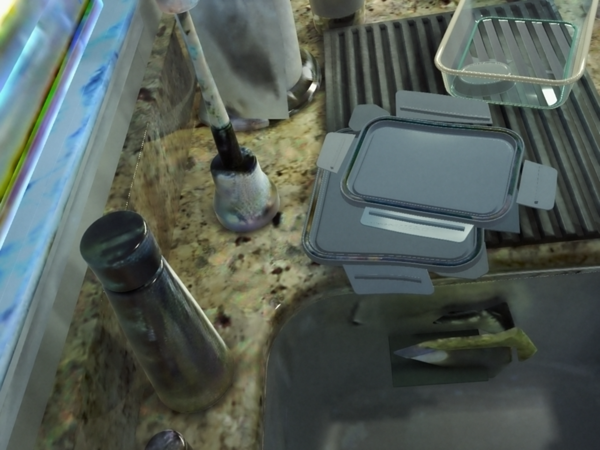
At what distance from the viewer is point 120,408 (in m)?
0.509

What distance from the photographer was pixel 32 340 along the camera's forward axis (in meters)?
0.413

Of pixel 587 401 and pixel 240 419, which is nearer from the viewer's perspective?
pixel 240 419

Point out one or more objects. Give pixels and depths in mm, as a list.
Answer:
- brush holder (251,203): 642 mm
- grey lid (436,162): 634 mm
- clear glass food container (540,90): 659 mm
- dark cylindrical bottle (130,278): 417 mm

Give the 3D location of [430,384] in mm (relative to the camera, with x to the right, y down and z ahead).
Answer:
(134, 164, 629)

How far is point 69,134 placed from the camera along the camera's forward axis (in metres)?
0.494

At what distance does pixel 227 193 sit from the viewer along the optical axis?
0.634 m

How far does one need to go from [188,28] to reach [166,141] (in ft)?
0.645

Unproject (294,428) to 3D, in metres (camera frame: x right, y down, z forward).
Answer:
(-0.006, 0.217, 0.652)

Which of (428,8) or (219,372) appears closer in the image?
(219,372)

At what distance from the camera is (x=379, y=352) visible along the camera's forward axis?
69.7cm

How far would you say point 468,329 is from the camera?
660 mm

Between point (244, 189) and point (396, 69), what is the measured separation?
28.3cm

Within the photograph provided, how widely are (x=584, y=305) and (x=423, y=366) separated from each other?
6.92 inches

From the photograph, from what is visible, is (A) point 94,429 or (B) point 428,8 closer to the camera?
(A) point 94,429

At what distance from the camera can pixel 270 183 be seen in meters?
0.663

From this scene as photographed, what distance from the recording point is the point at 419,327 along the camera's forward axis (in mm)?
660

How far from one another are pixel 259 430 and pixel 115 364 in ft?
0.442
